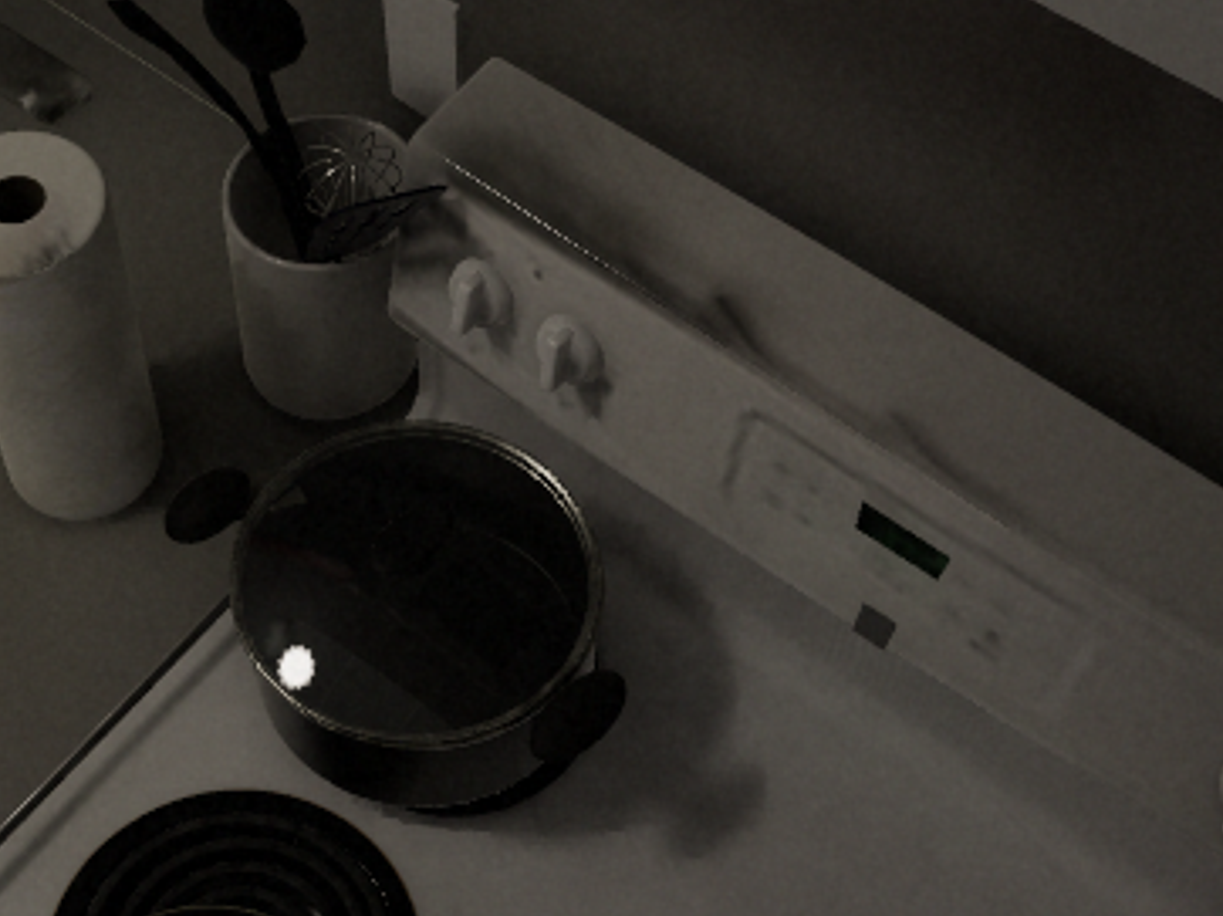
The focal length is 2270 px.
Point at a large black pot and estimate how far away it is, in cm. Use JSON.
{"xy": [434, 765], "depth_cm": 137.7}
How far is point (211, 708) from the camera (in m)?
1.502
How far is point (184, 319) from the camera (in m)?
1.660
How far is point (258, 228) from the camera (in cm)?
157.4
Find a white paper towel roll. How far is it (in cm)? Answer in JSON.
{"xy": [35, 282], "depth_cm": 134.2}
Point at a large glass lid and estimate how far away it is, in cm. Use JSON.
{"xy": [366, 559], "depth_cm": 138.4}
